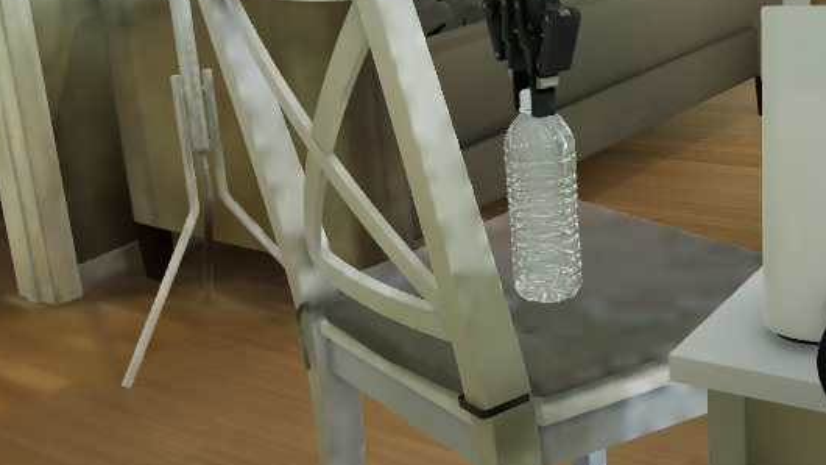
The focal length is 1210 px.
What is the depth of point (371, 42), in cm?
94.5
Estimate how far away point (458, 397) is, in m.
1.065
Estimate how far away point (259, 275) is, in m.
2.821
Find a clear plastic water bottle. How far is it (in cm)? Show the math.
Position in the image: (550, 219)
Edges: (538, 118), (548, 302)
Span in the image = √((548 - 538)² + (302 - 118)²) = 184 px
Actual span ≈ 16.8 cm
Depth = focal length · actual span / span in the image = 1210 · 16.8 / 184 = 110.5 cm
